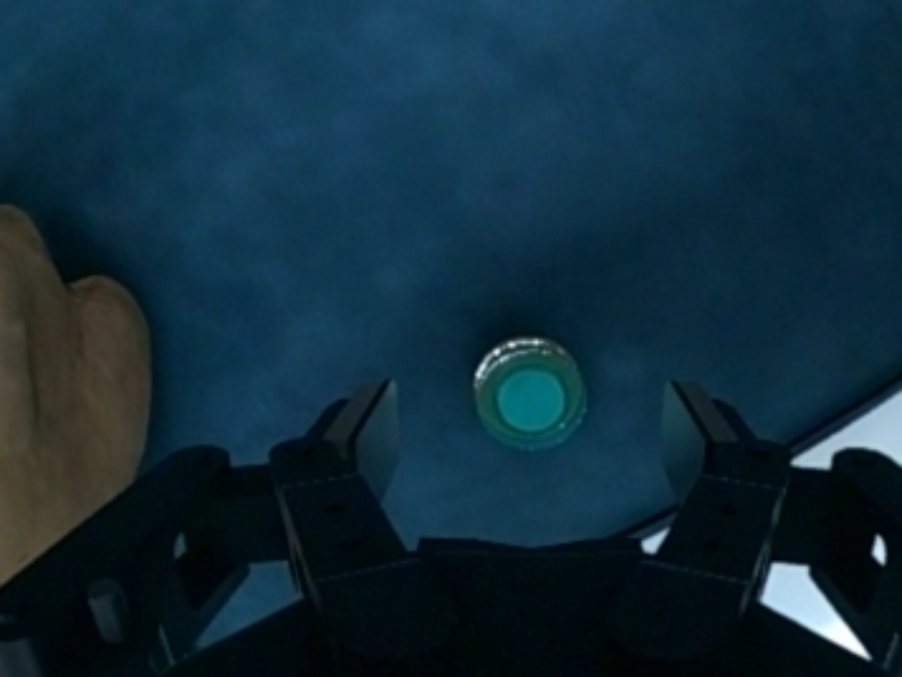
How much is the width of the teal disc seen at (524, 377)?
3.0 cm.

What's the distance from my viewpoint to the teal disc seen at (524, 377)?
17.7 cm.

